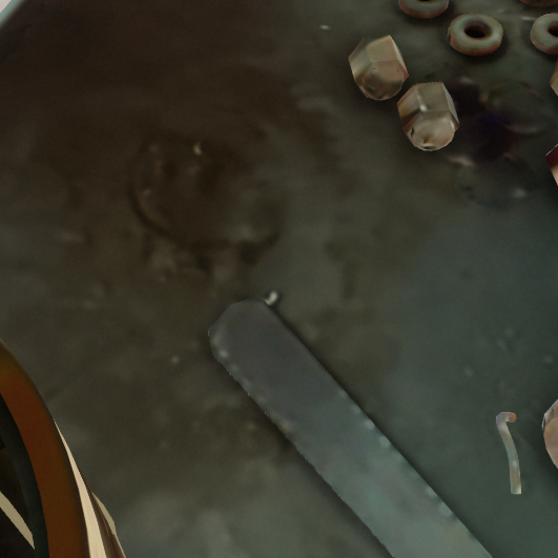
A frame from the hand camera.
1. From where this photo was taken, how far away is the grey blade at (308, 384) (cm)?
About 24.9 centimetres
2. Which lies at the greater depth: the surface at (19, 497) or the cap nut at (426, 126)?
The cap nut at (426, 126)
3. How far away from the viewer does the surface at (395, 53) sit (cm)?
About 30.5 centimetres
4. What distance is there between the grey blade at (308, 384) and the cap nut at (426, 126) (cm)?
About 9.9 centimetres
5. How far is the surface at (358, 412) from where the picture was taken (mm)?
About 245 millimetres
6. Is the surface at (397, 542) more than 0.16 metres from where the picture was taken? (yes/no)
Yes
